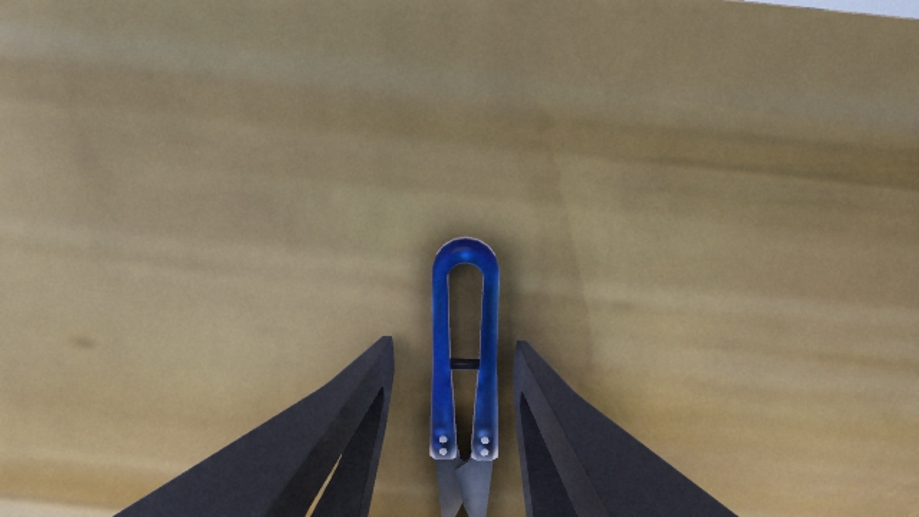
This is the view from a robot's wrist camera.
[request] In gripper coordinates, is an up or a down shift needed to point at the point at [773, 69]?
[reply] To aim directly at the point at [773, 69], the end effector must shift, in its own frame, up.
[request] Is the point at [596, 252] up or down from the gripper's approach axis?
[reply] In the tool frame, pointing straight at the point at [596, 252] requires the gripper to move up.
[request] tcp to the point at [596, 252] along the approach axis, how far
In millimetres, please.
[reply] 16 millimetres.
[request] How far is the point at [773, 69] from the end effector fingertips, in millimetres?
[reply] 120 millimetres from the fingertips.
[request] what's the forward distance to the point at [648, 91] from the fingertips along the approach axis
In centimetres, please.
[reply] About 2.8 centimetres.
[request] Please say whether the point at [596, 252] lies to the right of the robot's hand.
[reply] yes
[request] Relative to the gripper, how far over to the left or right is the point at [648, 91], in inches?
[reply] Roughly 2.1 inches to the right for the point at [648, 91].
